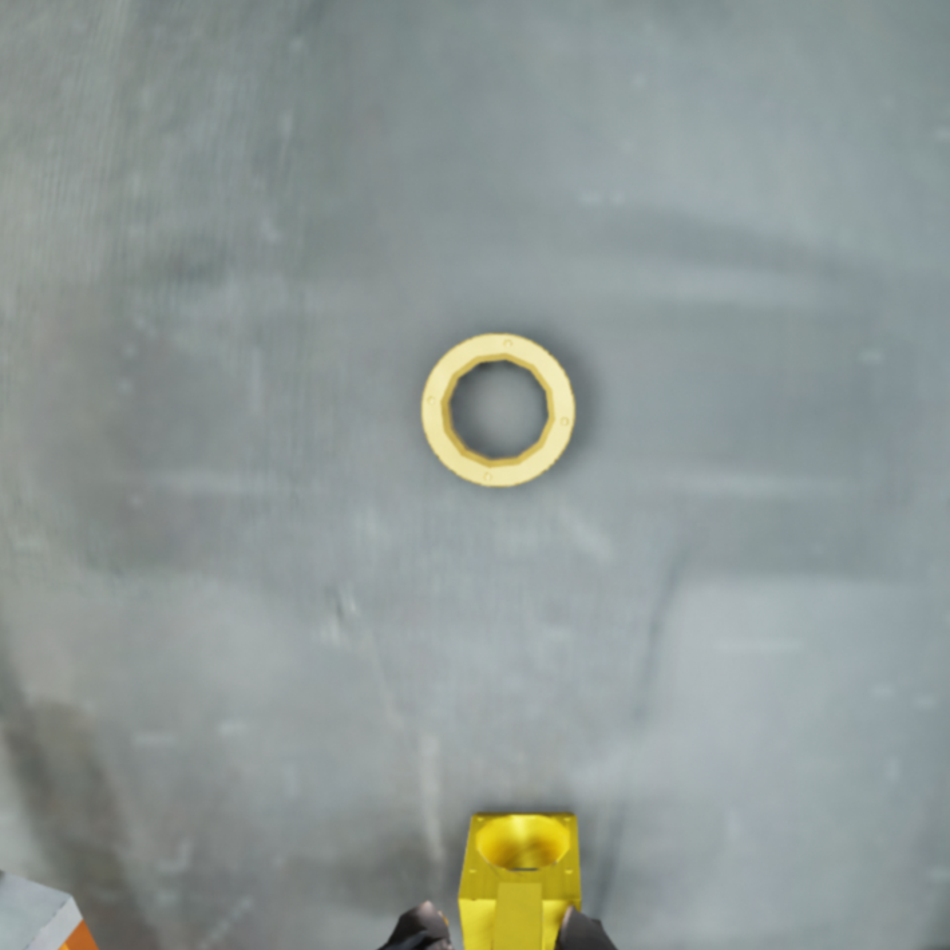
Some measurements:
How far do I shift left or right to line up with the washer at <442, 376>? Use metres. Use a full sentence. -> Relative to the jaws, the side-to-side position of the washer at <442, 376> is 0.011 metres left.
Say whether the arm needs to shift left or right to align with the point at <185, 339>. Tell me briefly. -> Measured against the claw, the point at <185, 339> lies left.
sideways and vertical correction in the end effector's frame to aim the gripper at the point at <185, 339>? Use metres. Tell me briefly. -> The gripper should go 0.062 metres left and 0.099 metres up.
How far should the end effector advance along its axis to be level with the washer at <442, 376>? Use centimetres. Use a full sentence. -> In the pointing direction, the distance still to close between the jaws and the washer at <442, 376> is 2.5 centimetres.
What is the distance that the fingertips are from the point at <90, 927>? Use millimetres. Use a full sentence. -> From the end effector fingertips to the point at <90, 927> it is 148 millimetres.
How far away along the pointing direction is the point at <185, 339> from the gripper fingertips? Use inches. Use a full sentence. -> The point at <185, 339> lies ahead of the gripper tips, along the gripper axis, by 1.2 inches.
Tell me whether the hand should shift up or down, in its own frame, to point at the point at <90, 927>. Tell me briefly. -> Go down.
